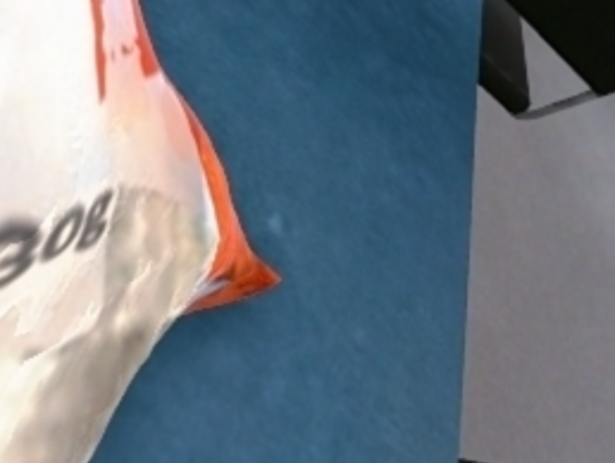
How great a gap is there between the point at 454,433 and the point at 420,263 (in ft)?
0.154

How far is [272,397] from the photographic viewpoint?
0.099m

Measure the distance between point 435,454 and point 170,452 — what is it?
0.076 meters

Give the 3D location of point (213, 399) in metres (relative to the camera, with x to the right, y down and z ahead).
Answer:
(-0.021, 0.034, 0.090)

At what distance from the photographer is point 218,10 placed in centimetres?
11.7

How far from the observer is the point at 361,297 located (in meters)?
0.125

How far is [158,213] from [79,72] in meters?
0.023

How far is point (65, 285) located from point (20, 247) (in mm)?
12

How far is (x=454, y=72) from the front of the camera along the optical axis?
205mm

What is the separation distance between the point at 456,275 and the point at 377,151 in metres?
0.050

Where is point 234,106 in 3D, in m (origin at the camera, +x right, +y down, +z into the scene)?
(-0.021, -0.036, 0.112)

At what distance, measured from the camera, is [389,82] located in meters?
0.167

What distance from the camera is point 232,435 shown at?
0.298 feet

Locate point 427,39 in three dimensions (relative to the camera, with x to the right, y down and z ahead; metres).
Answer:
(0.055, -0.092, 0.199)

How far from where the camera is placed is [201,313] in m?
0.092

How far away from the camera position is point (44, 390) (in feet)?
0.108

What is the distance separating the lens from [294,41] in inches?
5.36
